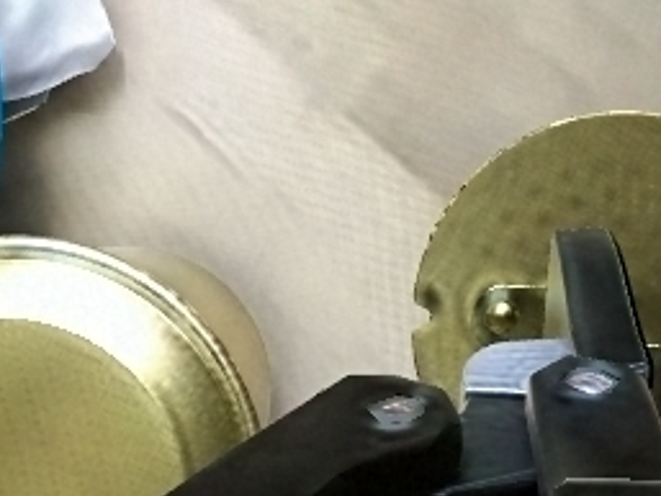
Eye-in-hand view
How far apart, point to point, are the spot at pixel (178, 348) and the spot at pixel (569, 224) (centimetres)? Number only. 6
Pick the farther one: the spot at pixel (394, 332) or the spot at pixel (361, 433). spot at pixel (394, 332)
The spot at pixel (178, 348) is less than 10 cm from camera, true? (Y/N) N
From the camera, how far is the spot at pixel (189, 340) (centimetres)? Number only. 21
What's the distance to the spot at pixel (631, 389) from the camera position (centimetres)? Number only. 12
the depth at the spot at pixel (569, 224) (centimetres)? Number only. 19
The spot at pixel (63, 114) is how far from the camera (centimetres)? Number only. 27
